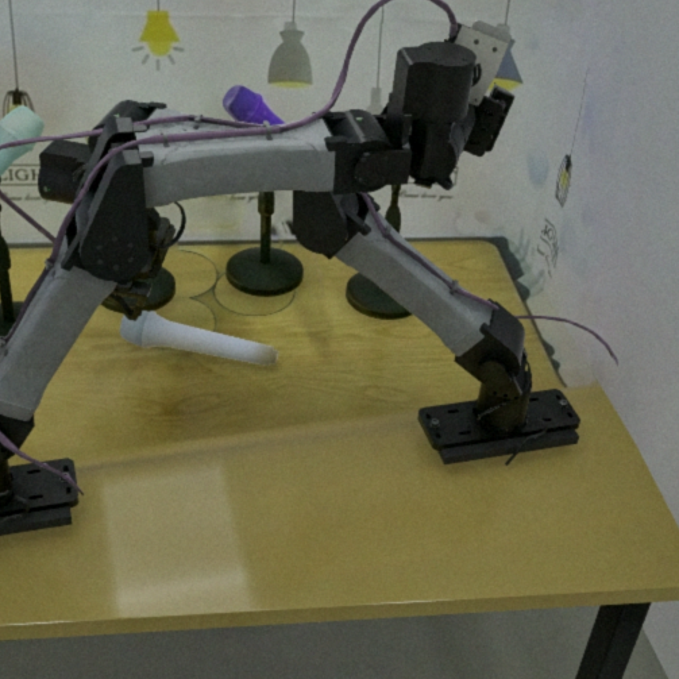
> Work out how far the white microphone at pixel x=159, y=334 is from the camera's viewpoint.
144 centimeters
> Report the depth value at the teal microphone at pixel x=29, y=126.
130 centimeters
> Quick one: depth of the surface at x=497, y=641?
204 centimeters
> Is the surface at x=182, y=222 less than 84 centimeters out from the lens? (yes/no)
No
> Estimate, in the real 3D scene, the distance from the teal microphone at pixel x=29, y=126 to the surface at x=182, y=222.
22 centimeters
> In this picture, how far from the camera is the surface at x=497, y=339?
125 centimeters
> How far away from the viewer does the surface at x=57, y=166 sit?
126 centimeters
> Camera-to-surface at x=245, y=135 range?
100 centimeters
